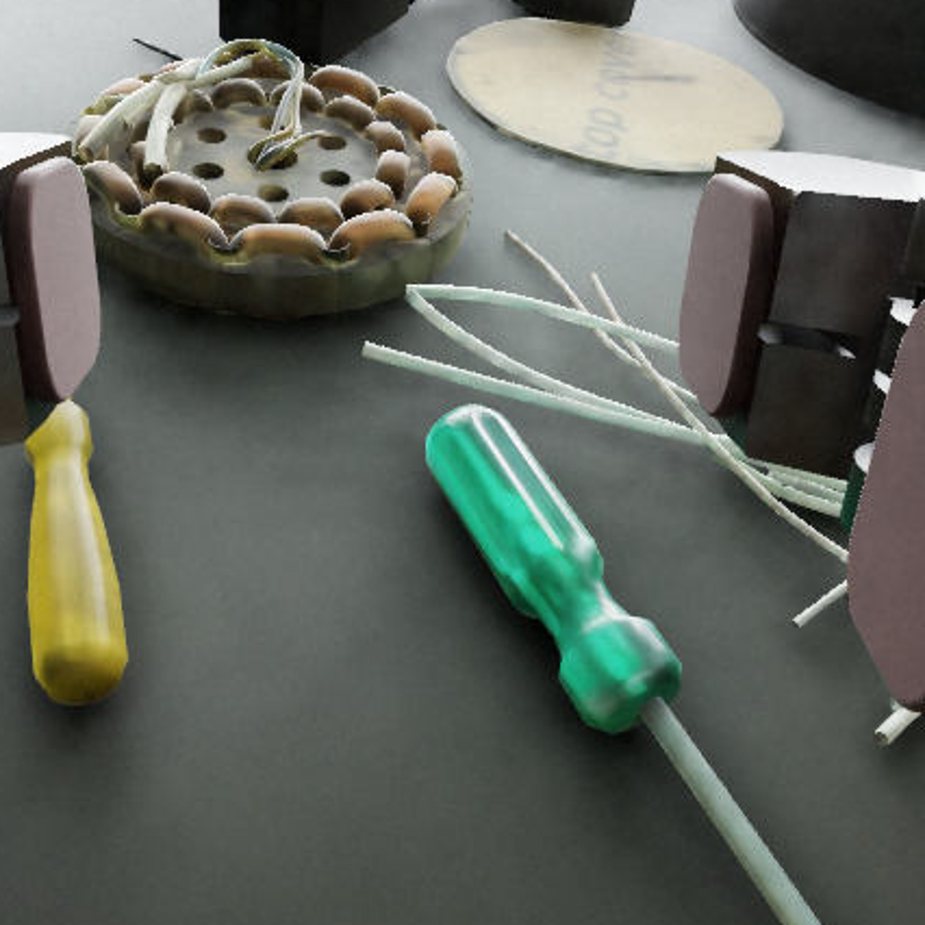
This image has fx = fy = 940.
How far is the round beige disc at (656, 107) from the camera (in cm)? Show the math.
Actual span ~ 14.7 cm
Opposite edges: (447, 63), (781, 134)
Span in the image = sqrt((781 - 447)**2 + (134 - 63)**2) = 341 px
Distance = focal length * actual span / span in the image = 940 * 14.7 / 341 = 40.5 cm
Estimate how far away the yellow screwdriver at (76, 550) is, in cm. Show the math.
Actual span ~ 1.6 cm
Opposite edges: (30, 555), (110, 548)
Span in the image = sqrt((110 - 30)**2 + (555 - 548)**2) = 80 px
Distance = focal length * actual span / span in the image = 940 * 1.6 / 80 = 18.8 cm
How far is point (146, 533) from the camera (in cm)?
22.1
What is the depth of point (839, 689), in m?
0.211
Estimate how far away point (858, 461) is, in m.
0.103
